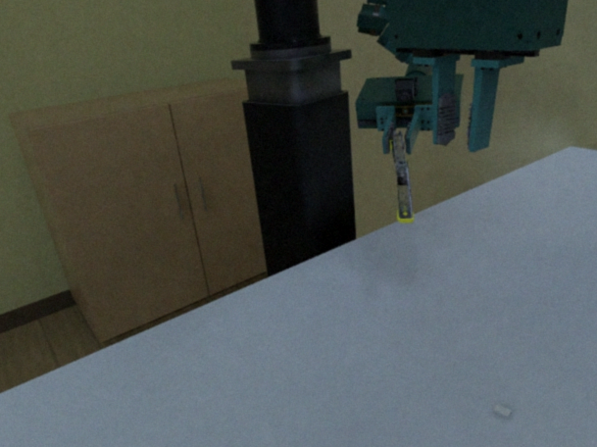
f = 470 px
Checking the point at x=580, y=376 against the point at x=121, y=298, the farther from the camera turns out to be the point at x=121, y=298.
Comparing the point at x=105, y=444 and the point at x=99, y=356, the smaller distance from the camera belongs to the point at x=105, y=444.
From the camera's viewpoint, the closer of the point at x=403, y=199 and the point at x=59, y=77 is the point at x=403, y=199.
In camera coordinates, the point at x=411, y=315 has a depth of 59.5 centimeters.
